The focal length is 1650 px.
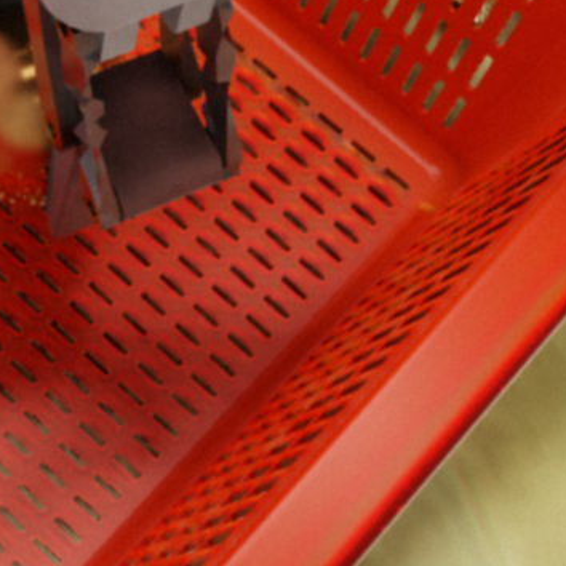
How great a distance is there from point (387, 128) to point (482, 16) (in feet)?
0.136

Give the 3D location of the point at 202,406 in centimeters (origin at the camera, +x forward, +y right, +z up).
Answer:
(43.3, -2.1, -3.3)

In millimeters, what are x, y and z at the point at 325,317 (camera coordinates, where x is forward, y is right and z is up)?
(447, 11, -9)

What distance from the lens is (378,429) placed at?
326 mm

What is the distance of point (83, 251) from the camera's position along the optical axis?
17.42 inches

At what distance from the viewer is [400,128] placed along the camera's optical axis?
1.541 feet

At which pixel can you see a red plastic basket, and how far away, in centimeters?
(352, 453), 32.3 centimeters

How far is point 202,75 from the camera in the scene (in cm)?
31.6

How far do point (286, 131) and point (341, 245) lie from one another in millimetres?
37

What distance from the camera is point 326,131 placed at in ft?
1.532

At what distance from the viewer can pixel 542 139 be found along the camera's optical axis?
41.4 centimetres

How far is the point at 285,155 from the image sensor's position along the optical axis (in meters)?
0.462

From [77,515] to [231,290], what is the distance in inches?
2.92

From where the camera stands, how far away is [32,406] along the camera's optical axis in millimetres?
426

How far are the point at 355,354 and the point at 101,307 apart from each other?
89 mm

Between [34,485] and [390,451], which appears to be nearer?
[390,451]
